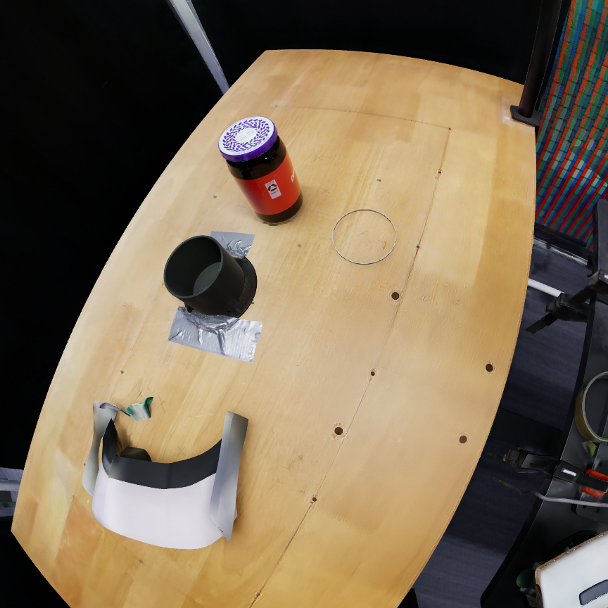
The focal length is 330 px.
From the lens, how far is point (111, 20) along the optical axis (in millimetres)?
452

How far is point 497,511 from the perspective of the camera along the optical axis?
0.878m

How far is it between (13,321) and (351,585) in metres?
0.791

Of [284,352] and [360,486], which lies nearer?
[360,486]

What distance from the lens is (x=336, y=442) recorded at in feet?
1.038

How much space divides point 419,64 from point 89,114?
0.705m

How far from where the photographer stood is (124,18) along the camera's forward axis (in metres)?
0.468

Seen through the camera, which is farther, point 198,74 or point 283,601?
point 198,74

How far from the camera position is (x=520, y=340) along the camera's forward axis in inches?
42.29

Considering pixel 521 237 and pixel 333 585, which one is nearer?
pixel 333 585

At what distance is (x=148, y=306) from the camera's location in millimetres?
426

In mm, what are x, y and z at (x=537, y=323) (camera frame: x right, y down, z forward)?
(401, 31, 465)

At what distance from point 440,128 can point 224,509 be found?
1.890 ft

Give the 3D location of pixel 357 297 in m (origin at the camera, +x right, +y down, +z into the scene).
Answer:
(0.061, -0.008, 0.367)

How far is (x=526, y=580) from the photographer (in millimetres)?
206

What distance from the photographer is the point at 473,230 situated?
0.364 meters

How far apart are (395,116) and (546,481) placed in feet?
1.812
